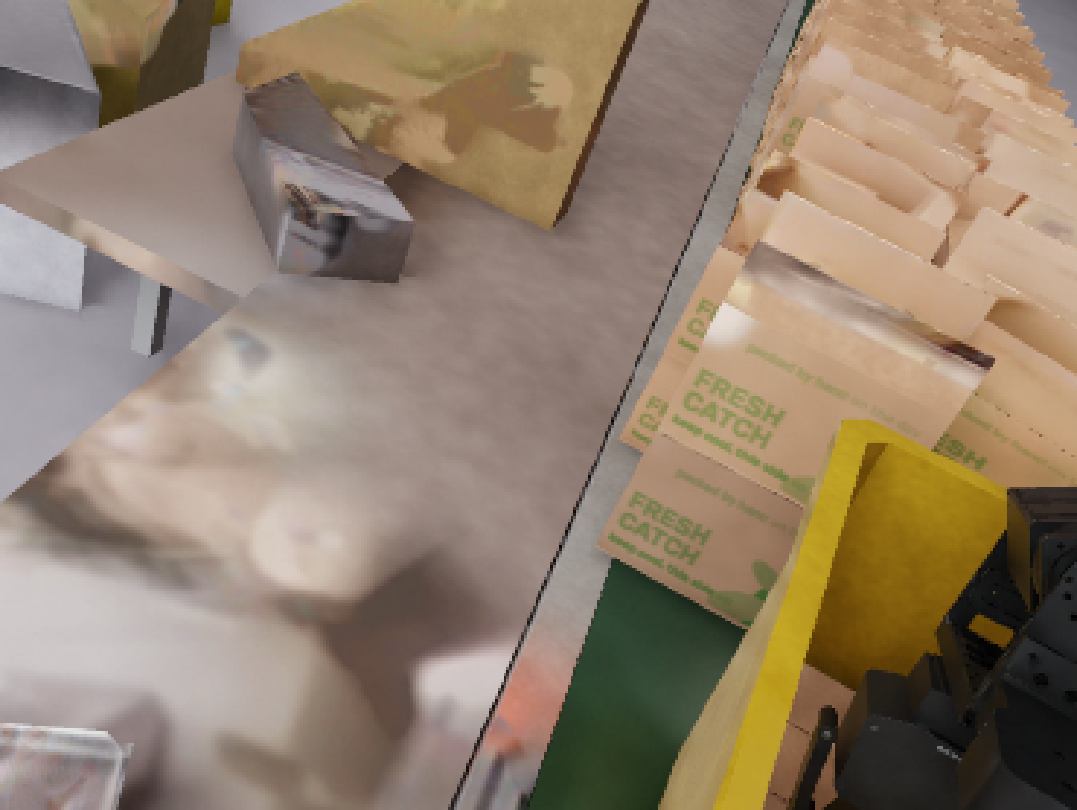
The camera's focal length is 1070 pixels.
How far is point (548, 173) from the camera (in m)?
1.383
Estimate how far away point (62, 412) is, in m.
1.370
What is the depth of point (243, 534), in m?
0.841
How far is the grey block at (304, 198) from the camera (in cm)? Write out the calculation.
True size ≈ 14.8 cm
Edges: (262, 233), (361, 154)
Apparent size = sqrt((361 - 262)^2 + (233 - 154)^2) = 127 px
Depth = focal length * true size / apparent size = 1070 * 14.8 / 127 = 124.7 cm
